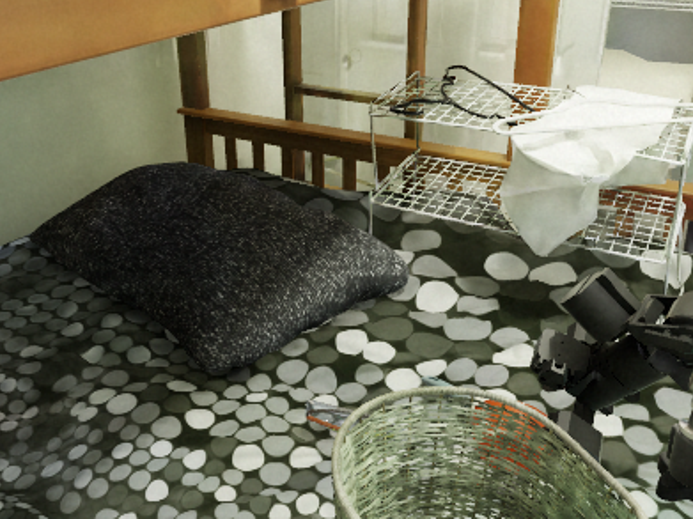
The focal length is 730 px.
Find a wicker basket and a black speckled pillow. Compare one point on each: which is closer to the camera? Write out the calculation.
Wicker basket: at (344, 496), depth ≈ 60.0 cm
Black speckled pillow: at (293, 259), depth ≈ 131.7 cm
Compare the depths: 60.0 < 131.7
Closer to the camera: wicker basket
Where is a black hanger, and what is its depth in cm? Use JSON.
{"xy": [445, 101], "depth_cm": 139.7}
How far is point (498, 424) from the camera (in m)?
0.758
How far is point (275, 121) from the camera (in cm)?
204.3
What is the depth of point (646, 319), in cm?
76.5
